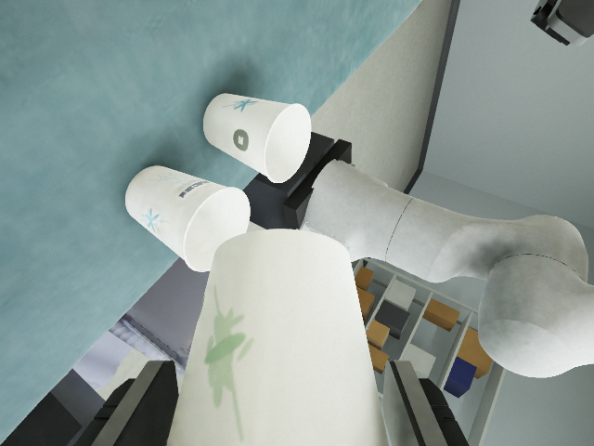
<question>How far away does the white paper cup at x=273, y=132 sit from the point where this was shot?</question>
<answer>Roughly 13.7 in</answer>
<question>closer to camera: the spot at x=159, y=163 or the spot at x=5, y=154?</question>
<answer>The spot at x=5, y=154</answer>
<question>When you look at this photo, can you tell me which of the two, the spot at x=259, y=138 or the spot at x=273, y=191, is positioned farther away from the camera that took it?</question>
<answer>The spot at x=273, y=191</answer>
<question>Determine the additional camera distance of the spot at x=22, y=333 over the spot at x=358, y=428.</question>
<answer>Roughly 6.8 in</answer>
<question>Please tell me the depth of the spot at x=95, y=329 as seen from the camera.</question>
<answer>Roughly 12.3 in</answer>
<question>Q: distance between the white paper cup at x=273, y=132 and the spot at x=159, y=163?</question>
<answer>Roughly 4.5 in</answer>
<question>Can you estimate how far the spot at x=259, y=138 is from the spot at x=5, y=154?</question>
<answer>Roughly 6.4 in</answer>
